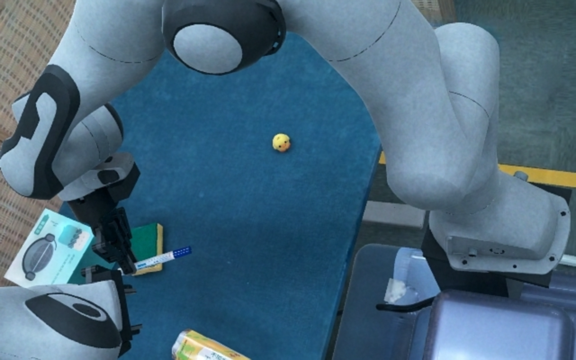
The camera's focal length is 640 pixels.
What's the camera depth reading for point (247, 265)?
1.20 m
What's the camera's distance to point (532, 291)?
1.33 m
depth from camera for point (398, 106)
0.72 m
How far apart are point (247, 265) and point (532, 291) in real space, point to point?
0.60 m
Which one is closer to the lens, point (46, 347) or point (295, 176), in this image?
Point (46, 347)
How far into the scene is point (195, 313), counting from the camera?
1.19 m
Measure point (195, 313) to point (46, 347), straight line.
0.56 m
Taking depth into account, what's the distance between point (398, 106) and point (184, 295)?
0.67 m
